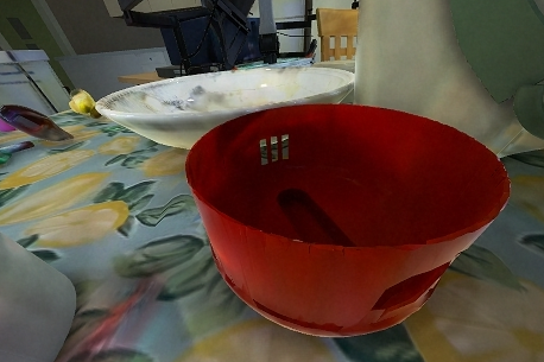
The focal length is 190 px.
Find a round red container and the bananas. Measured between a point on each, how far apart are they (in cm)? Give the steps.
Round red container: at (377, 190), depth: about 13.0 cm
Bananas: at (78, 105), depth: about 39.5 cm
Offset across the image: about 51.3 cm
Depth offset = 39.5 - 13.0 = 26.5 cm
Total distance = sqrt(offset across the image^2 + depth offset^2) = sqrt(51.3^2 + 26.5^2) = 57.7 cm
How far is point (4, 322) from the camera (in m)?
0.070
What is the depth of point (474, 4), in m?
0.094
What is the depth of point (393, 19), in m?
0.129
